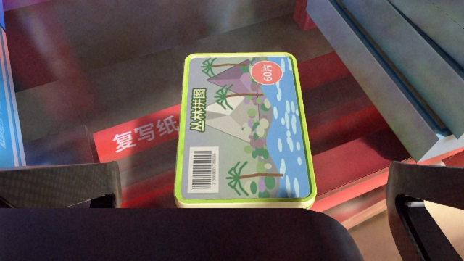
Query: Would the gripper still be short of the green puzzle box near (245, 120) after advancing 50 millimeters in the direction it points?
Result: Yes
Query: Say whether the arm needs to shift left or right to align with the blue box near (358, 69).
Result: right
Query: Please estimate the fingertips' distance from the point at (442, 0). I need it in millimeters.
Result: 120
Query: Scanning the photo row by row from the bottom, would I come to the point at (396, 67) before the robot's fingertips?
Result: No
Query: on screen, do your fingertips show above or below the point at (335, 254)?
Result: Above
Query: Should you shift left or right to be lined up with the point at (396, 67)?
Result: right
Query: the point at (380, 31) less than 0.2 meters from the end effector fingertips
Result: Yes
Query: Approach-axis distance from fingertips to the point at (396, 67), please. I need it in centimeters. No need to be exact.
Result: 9
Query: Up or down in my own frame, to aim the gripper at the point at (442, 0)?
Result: up
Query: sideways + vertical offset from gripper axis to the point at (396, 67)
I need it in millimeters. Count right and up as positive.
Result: 84, 23
